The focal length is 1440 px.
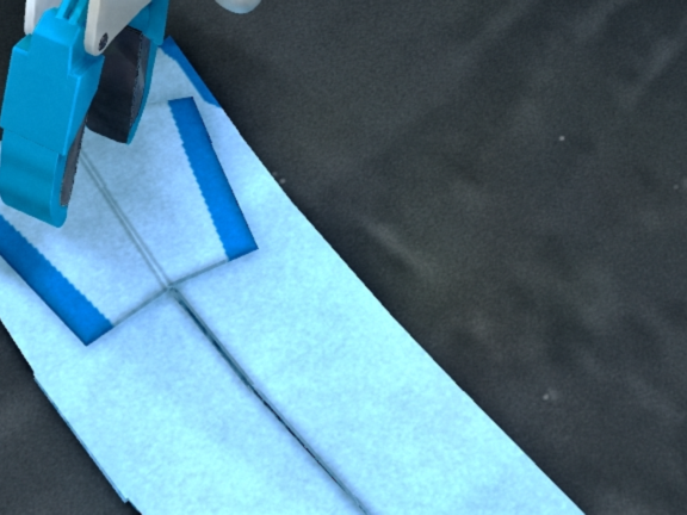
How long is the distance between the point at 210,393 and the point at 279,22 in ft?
0.773

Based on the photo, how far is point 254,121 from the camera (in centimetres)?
79.9

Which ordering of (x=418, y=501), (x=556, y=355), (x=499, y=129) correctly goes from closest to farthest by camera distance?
(x=418, y=501) → (x=556, y=355) → (x=499, y=129)

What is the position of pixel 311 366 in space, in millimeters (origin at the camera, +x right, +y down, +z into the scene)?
(-16, 54, 719)

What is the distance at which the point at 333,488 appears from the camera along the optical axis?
693 millimetres

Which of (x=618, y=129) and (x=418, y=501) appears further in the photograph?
(x=618, y=129)

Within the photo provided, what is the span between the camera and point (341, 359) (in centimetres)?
72.2

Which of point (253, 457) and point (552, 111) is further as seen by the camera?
point (552, 111)

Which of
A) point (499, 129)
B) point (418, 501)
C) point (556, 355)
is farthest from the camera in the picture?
point (499, 129)

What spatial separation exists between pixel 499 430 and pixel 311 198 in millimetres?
164

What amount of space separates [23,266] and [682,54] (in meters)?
0.388

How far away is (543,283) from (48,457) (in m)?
0.267

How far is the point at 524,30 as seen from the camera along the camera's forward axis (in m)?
0.831

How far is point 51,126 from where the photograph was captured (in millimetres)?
616

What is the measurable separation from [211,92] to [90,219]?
108 millimetres

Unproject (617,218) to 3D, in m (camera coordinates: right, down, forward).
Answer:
(0.148, -0.021, 0.775)

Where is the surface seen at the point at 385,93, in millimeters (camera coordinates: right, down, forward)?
(24, -92, 809)

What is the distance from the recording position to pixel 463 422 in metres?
0.709

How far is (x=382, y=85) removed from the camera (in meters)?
0.811

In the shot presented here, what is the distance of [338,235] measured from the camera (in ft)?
2.515

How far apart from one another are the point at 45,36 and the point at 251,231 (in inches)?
7.66

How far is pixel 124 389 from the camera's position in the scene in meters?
0.714
